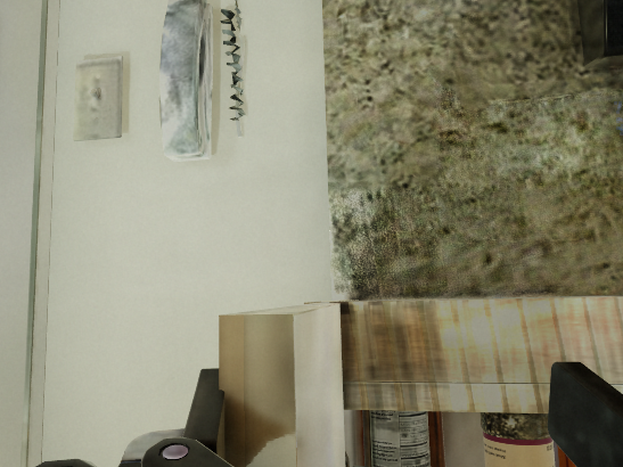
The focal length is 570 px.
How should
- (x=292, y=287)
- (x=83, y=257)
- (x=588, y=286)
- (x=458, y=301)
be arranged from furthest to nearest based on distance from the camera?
1. (x=83, y=257)
2. (x=292, y=287)
3. (x=588, y=286)
4. (x=458, y=301)

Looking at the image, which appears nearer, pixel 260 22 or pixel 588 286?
pixel 588 286

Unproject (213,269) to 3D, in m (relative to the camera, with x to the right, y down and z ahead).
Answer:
(-0.124, 0.045, 0.715)

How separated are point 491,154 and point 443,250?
12.2cm

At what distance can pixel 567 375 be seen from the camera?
0.148 m

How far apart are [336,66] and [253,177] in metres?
0.172

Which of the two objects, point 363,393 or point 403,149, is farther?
point 403,149

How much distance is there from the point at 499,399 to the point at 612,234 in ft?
1.132

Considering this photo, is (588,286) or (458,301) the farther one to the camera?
(588,286)

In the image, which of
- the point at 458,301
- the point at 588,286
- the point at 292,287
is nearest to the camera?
the point at 458,301

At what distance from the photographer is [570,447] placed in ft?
0.484

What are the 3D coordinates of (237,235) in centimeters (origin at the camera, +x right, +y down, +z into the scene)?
(-9.4, 0.2, 71.5)

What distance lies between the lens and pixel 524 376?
0.369 metres

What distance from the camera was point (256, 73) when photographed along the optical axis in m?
0.735

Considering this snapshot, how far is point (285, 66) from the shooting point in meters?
0.730

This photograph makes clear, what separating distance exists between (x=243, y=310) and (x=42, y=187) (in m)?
0.332

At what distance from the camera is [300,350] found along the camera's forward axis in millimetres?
146

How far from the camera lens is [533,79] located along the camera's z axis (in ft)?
2.167

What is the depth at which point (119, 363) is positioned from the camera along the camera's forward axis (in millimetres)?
721

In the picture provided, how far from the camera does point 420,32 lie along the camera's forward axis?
27.09 inches

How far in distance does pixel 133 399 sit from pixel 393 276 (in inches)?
14.13

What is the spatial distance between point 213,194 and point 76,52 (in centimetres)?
29.5

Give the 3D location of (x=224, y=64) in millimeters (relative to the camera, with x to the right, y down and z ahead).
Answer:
(-115, -224, 743)
